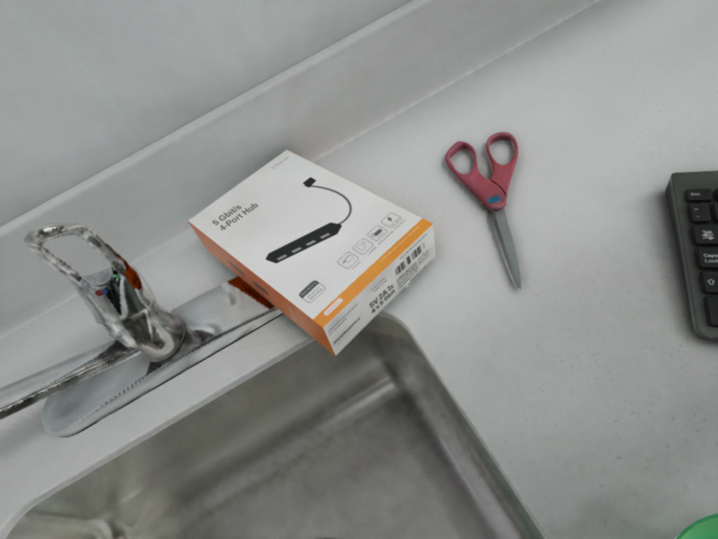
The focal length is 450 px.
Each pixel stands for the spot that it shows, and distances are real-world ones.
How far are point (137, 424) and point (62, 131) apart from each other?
261 millimetres

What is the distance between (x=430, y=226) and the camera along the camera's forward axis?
0.363 metres

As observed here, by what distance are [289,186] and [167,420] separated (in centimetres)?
23.1

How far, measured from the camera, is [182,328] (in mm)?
395

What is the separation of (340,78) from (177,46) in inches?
6.09

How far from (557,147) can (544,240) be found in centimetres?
11.0

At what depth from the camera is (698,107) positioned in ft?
1.341

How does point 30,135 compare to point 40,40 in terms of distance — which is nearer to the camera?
point 40,40

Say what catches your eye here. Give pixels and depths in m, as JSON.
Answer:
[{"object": "faucet", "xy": [118, 285], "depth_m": 0.327}, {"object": "red-handled scissors", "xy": [487, 195], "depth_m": 0.406}]

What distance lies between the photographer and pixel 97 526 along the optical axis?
45.5 centimetres

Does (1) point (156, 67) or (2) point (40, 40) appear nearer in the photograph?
(2) point (40, 40)

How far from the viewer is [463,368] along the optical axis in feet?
1.097

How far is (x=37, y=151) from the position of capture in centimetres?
39.5

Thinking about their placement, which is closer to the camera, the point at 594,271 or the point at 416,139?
the point at 594,271

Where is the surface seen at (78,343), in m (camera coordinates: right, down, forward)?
(-0.281, 0.074, 0.453)

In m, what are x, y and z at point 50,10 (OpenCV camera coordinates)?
(-0.229, -0.192, 0.335)

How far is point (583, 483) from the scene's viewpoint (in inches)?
10.83

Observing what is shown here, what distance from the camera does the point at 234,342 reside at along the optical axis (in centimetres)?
40.2
